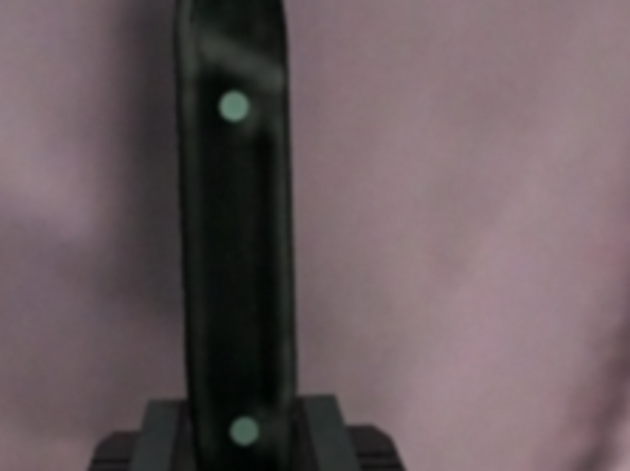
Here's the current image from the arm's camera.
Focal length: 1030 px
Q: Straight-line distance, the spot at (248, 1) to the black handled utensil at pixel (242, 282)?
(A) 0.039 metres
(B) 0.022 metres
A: (A) 0.039 metres
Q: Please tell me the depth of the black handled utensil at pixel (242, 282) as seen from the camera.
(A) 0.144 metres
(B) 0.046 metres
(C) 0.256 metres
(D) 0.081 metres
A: (A) 0.144 metres
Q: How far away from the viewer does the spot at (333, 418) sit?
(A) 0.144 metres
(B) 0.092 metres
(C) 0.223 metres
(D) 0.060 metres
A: (A) 0.144 metres
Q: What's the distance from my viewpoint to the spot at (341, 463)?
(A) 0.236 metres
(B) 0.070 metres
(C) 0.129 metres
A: (C) 0.129 metres
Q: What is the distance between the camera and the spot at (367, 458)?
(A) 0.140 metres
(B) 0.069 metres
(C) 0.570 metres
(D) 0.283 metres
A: (A) 0.140 metres
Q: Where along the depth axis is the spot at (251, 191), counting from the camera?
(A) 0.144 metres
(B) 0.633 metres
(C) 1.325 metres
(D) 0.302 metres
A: (A) 0.144 metres
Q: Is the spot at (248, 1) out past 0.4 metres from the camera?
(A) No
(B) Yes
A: (A) No
